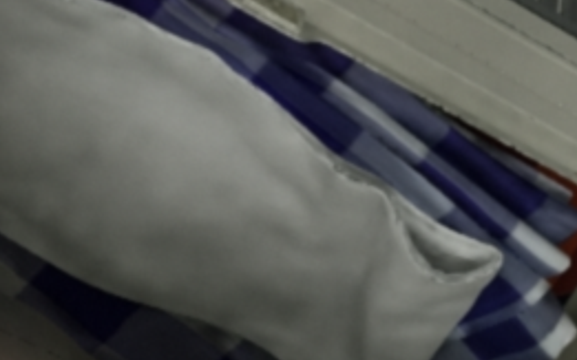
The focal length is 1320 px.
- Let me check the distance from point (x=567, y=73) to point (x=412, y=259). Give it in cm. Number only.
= 10.4
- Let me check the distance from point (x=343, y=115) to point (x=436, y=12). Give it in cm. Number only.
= 5.4
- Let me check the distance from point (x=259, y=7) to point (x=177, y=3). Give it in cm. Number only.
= 3.8
